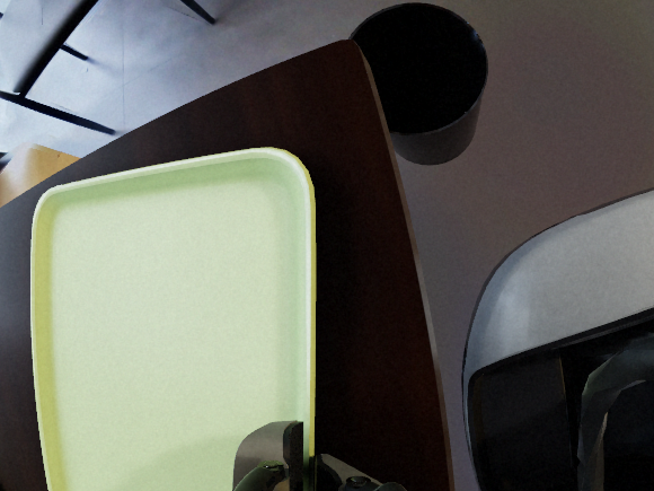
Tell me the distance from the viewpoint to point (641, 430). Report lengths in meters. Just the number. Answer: 0.502
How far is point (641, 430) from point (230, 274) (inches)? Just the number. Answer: 26.4
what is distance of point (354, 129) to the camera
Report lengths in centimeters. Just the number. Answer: 20.0
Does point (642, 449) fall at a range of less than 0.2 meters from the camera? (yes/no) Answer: No
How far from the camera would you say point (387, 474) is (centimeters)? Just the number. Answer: 18.3
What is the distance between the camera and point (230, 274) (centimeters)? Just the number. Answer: 21.1
